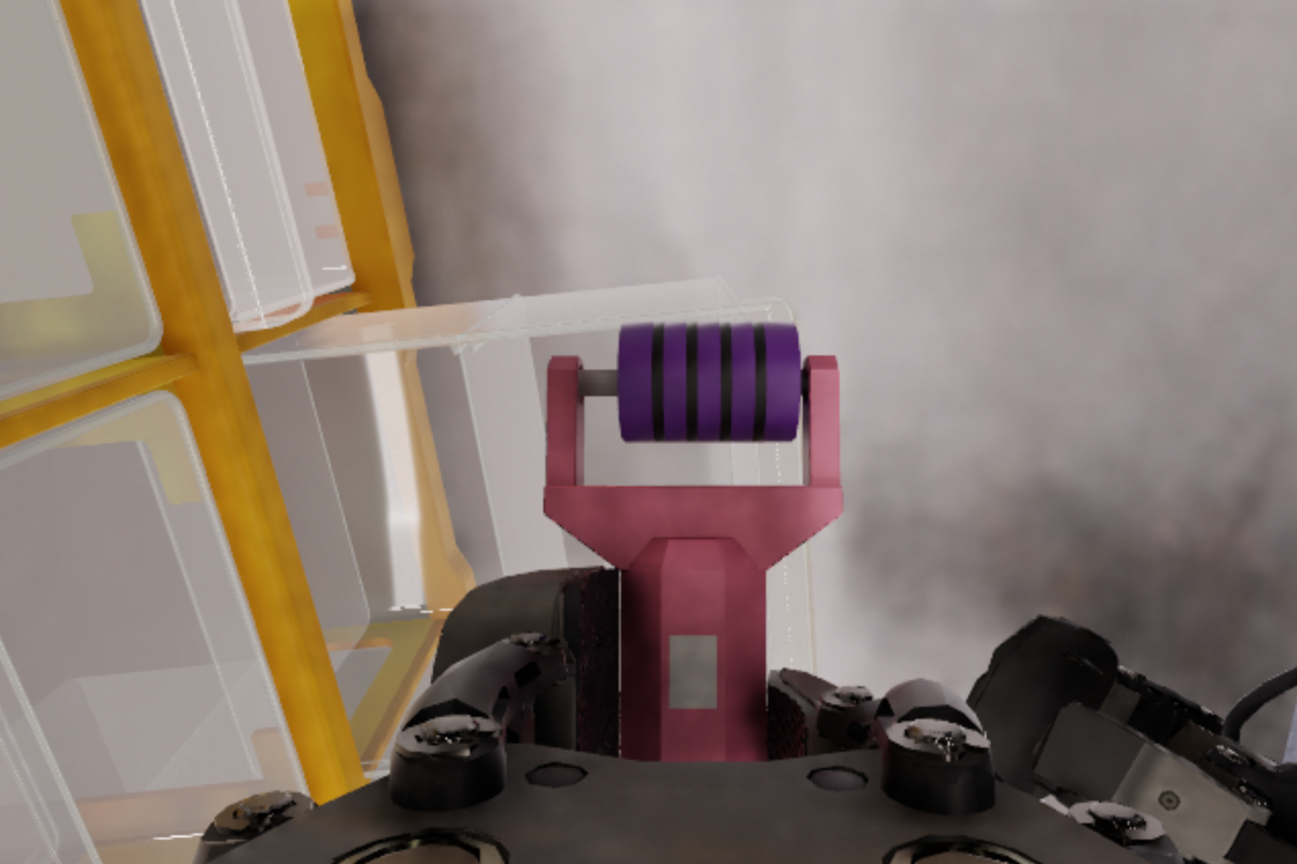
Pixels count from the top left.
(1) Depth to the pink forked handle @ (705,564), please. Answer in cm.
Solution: It's about 12.9 cm away.
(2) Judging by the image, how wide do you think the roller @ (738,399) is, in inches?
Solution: I'd say 0.9 in.
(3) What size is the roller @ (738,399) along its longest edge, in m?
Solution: Probably 0.042 m.
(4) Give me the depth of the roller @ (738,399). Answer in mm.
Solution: 133 mm, roughly.
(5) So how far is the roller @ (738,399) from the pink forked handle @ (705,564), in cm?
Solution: They're about 2.9 cm apart.
